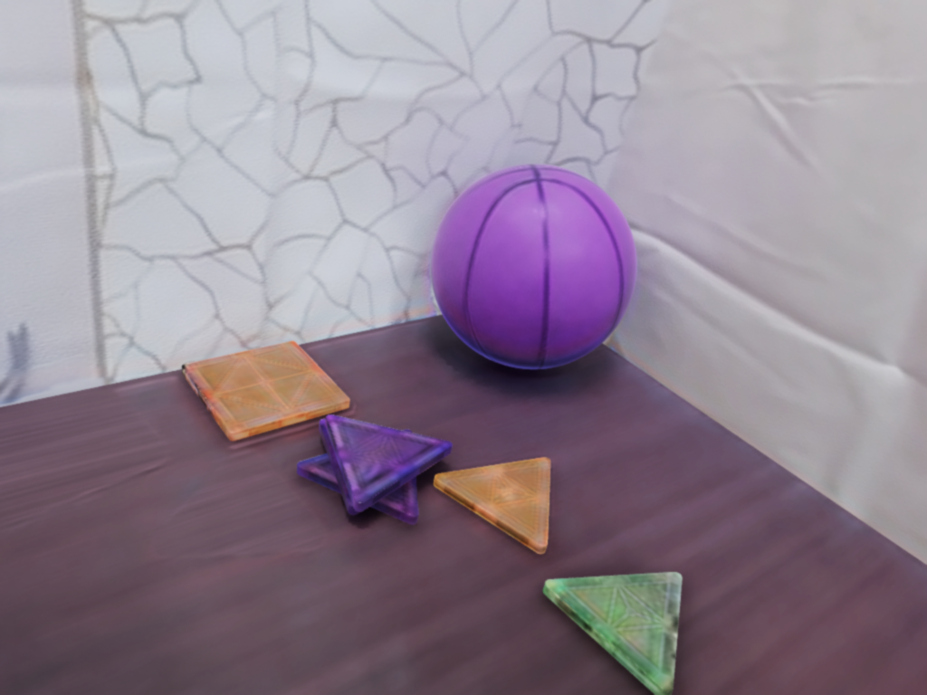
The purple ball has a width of 13 cm.
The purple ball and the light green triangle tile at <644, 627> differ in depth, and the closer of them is the light green triangle tile.
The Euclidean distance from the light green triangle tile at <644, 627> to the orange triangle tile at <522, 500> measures 9 cm.
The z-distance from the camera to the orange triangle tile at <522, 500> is 40 cm.
